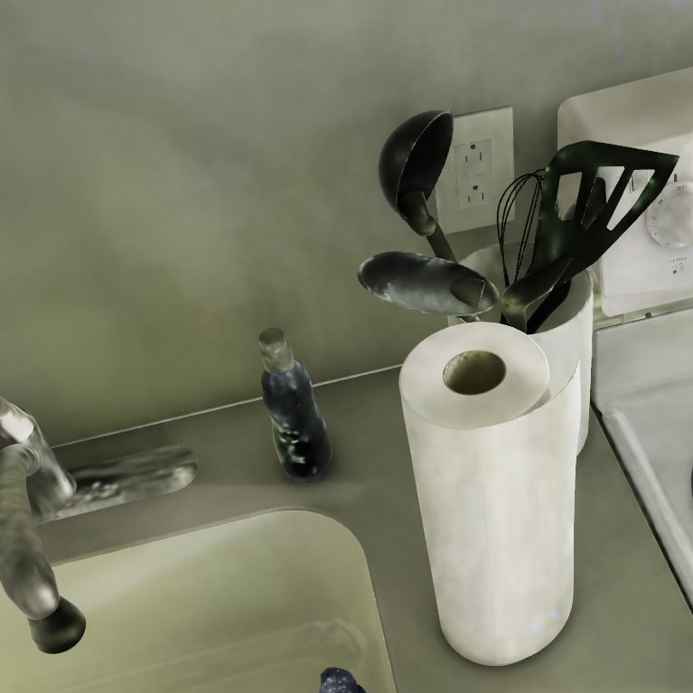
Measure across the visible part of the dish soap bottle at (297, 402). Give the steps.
Actual size ≈ 4.4 cm
Edge pixels: (268, 411), (314, 398)
Apparent size = √((314 - 268)² + (411 - 398)²) = 48 px
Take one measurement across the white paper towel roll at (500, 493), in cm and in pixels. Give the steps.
Actual size ≈ 11.0 cm
Edge pixels: (417, 493), (574, 493)
Apparent size = 574 - 417 = 157 px
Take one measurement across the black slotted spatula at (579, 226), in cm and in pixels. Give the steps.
Actual size ≈ 6.7 cm
Edge pixels: (542, 192), (606, 251)
Apparent size = √((606 - 542)² + (251 - 192)²) = 87 px
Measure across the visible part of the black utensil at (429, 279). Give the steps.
Actual size ≈ 4.1 cm
Edge pixels: (422, 312), (434, 257)
Apparent size = √((434 - 422)² + (312 - 257)²) = 56 px
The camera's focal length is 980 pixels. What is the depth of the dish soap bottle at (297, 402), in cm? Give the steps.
Depth = focal length · actual size / apparent size = 980 · 4.4 / 48 = 89.8 cm
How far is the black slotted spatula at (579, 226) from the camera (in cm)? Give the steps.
Depth = focal length · actual size / apparent size = 980 · 6.7 / 87 = 75.5 cm
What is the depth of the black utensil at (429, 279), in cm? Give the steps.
Depth = focal length · actual size / apparent size = 980 · 4.1 / 56 = 71.7 cm
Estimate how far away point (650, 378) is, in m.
0.961
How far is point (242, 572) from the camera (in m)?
0.948
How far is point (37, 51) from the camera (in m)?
0.706
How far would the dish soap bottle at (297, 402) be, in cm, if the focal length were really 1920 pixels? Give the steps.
Depth = focal length · actual size / apparent size = 1920 · 4.4 / 48 = 176.0 cm
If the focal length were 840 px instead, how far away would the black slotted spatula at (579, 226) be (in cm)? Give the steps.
Depth = focal length · actual size / apparent size = 840 · 6.7 / 87 = 64.7 cm
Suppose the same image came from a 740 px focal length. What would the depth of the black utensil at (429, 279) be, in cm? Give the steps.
Depth = focal length · actual size / apparent size = 740 · 4.1 / 56 = 54.2 cm
